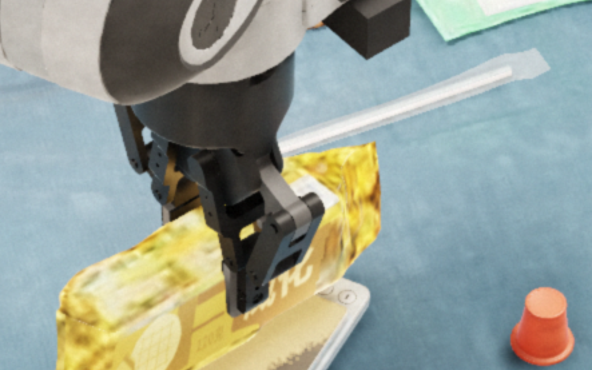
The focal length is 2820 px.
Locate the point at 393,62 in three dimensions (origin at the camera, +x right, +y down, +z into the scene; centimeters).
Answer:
(5.3, -6.7, 154.7)

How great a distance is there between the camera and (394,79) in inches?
60.52

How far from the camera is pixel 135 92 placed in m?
1.085

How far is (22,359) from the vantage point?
1.400 meters

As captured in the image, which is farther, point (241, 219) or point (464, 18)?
point (464, 18)

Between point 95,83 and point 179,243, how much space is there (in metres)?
0.262

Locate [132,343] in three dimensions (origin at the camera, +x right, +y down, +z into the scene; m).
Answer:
(-0.075, 0.074, 1.305)

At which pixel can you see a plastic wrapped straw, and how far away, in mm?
(500, 75), 1533 mm

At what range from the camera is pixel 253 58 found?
3.916 feet

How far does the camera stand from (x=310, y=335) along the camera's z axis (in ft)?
4.551

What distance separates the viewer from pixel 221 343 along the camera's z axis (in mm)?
1347

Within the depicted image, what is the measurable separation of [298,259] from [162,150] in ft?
0.262

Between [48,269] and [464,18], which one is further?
[464,18]

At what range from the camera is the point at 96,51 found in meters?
1.061

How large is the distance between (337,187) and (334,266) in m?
0.044

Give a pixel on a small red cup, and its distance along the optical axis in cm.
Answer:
(551,335), 138.9 cm

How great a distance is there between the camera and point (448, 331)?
141.3cm

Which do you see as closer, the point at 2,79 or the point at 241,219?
the point at 241,219

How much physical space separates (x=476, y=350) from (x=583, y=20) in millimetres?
250
